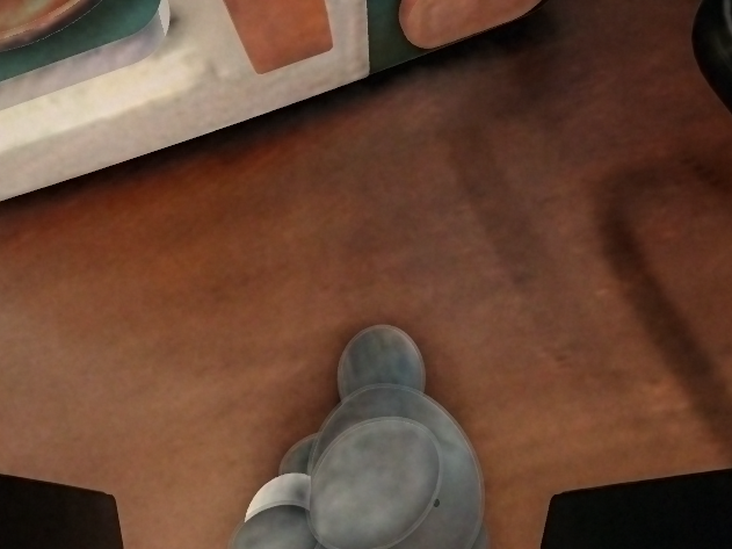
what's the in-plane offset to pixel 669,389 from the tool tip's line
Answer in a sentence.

Getting the TCP in line with pixel 669,389 takes 3.0 inches right and 0.1 inches up.

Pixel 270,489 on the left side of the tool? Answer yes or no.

yes

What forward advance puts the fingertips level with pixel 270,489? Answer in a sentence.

The approach depth from the fingertips to pixel 270,489 is about 0.7 inches.

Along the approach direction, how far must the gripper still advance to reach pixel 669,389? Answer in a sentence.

Counting only the direction the gripper points, pixel 669,389 is ahead of the jaw tips by 1.5 inches.

